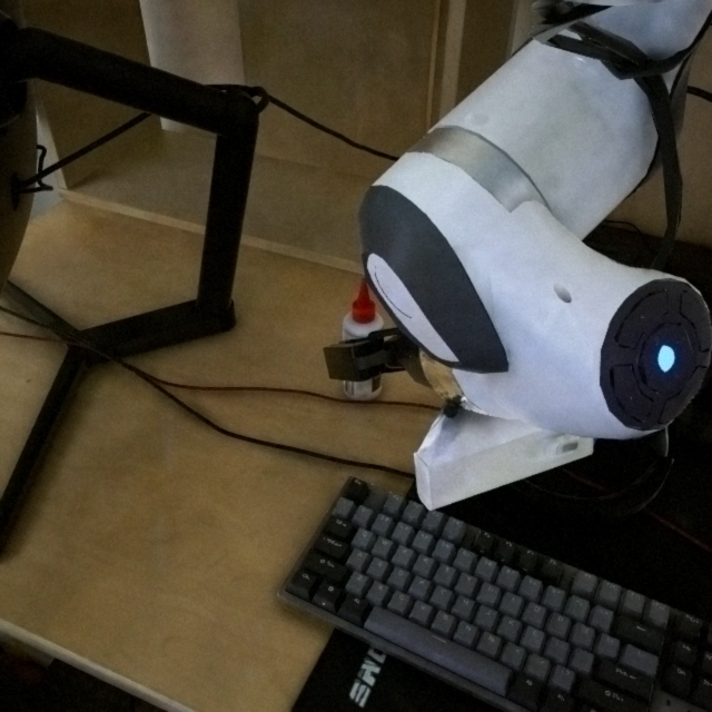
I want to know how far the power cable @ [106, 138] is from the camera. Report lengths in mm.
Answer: 715
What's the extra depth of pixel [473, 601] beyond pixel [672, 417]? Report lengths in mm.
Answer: 243
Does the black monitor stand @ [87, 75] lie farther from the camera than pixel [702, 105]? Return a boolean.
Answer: false
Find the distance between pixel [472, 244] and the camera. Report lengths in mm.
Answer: 317
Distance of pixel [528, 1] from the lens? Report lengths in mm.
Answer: 940
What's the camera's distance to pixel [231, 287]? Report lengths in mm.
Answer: 845
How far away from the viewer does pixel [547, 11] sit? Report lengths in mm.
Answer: 206
